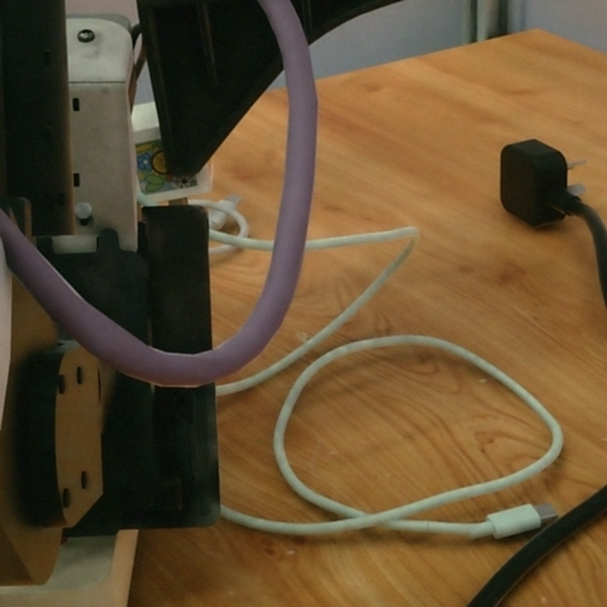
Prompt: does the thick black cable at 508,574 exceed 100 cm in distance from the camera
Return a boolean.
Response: False

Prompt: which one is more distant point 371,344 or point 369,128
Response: Point 369,128

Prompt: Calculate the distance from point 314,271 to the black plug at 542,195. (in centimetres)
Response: About 11.4 cm

